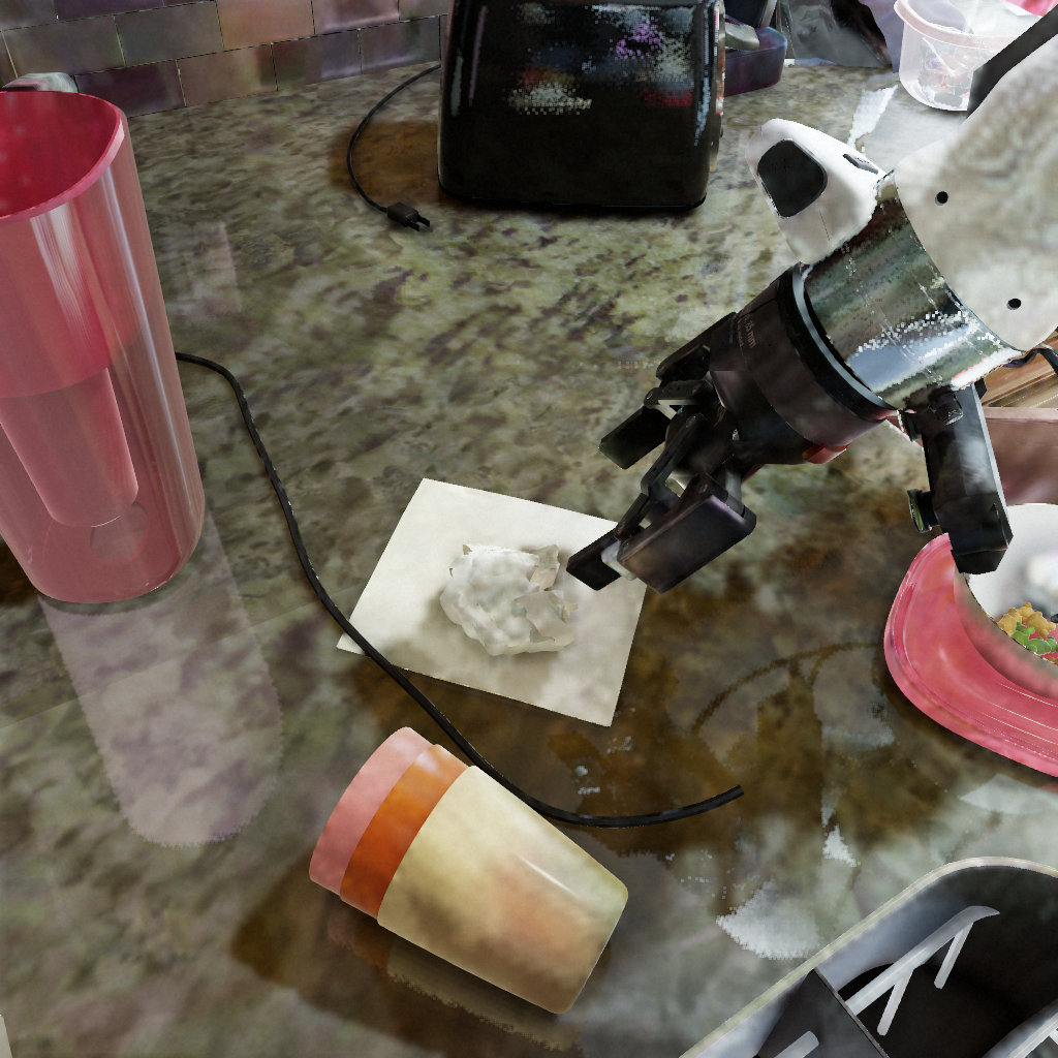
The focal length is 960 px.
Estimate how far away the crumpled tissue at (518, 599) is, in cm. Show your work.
Actual span: about 7.0 cm
Opposite edges: (440, 599), (566, 600)
Span in pixels = sqrt((566 - 440)^2 + (600 - 599)^2) = 126 px
Distance = focal length * actual span / span in pixels = 960 * 7.0 / 126 = 53.3 cm
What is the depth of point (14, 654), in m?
0.524
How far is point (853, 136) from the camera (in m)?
1.019
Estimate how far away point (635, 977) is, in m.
0.421
